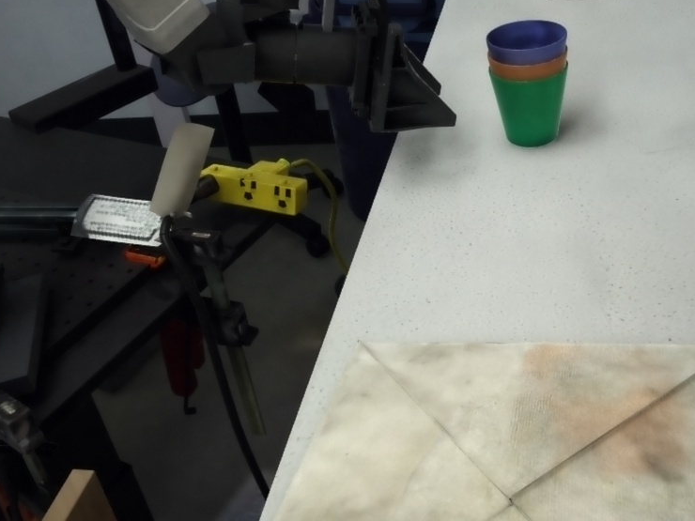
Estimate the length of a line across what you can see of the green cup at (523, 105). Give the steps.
Actual size ≈ 6.2 cm
Opposite edges: (498, 107), (562, 102)
Size in the image = sqrt((562 - 498)^2 + (107 - 102)^2) = 64 px
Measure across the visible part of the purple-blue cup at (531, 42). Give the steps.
Actual size ≈ 7.5 cm
Opposite edges: (486, 42), (566, 42)
Size in the image = 566 - 486 = 80 px
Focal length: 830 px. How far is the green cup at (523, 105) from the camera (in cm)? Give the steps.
Depth = focal length * actual size / size in the image = 830 * 6.2 / 64 = 80.4 cm
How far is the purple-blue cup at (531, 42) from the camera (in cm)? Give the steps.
Depth = focal length * actual size / size in the image = 830 * 7.5 / 80 = 77.8 cm
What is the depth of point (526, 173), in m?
0.799
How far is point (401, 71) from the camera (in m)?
0.762
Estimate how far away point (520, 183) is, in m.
0.784
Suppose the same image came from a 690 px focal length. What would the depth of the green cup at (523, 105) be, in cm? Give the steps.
Depth = focal length * actual size / size in the image = 690 * 6.2 / 64 = 66.8 cm
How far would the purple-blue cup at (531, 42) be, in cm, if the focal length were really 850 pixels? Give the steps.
Depth = focal length * actual size / size in the image = 850 * 7.5 / 80 = 79.7 cm
